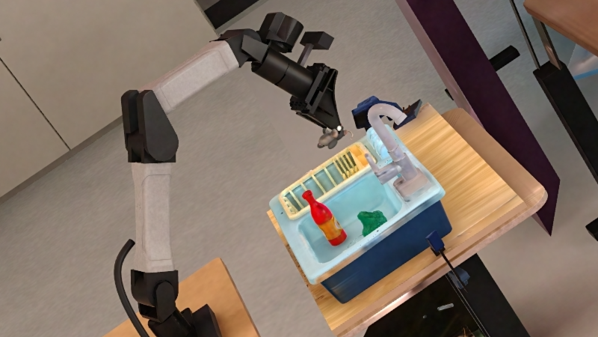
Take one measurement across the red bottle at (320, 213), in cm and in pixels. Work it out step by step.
Real span ~ 11.4 cm
Edge pixels: (305, 191), (341, 243)
Span in pixels = sqrt((341 - 305)**2 + (243 - 191)**2) = 63 px
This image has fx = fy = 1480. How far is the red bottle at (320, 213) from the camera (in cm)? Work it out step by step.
Depth = focal length * real span / span in pixels = 1480 * 11.4 / 63 = 267.8 cm
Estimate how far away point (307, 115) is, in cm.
283.7
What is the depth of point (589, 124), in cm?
347.4
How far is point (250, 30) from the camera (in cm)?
271.2
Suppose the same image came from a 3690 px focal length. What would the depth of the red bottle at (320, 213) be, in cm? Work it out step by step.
Depth = focal length * real span / span in pixels = 3690 * 11.4 / 63 = 667.7 cm
